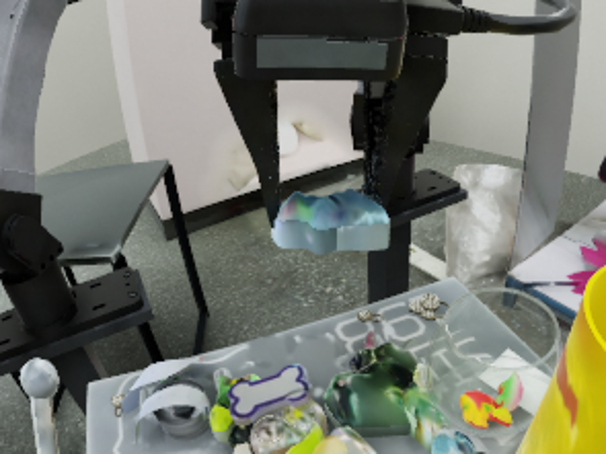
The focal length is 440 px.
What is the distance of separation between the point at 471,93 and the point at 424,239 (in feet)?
2.753

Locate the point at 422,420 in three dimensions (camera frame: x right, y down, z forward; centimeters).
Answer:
(7.0, 11.9, 24.2)

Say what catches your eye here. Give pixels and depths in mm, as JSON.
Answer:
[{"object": "pale blue block", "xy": [348, 208], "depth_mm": 183}]

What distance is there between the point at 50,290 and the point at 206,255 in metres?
0.854

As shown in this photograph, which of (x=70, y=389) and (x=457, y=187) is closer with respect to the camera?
(x=70, y=389)

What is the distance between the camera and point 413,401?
251 millimetres

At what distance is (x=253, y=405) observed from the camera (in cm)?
26.3

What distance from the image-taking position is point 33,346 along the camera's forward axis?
1.169 ft

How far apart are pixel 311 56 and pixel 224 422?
24.4 cm

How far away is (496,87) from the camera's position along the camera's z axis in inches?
61.35

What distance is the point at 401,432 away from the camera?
25.8cm

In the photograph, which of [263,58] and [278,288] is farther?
[278,288]

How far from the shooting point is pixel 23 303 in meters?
0.343

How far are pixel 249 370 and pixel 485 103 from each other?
1634 mm

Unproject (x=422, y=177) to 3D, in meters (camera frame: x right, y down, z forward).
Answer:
(0.162, -0.068, 0.579)

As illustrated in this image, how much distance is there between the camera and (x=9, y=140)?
12.01 inches

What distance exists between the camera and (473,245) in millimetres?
922
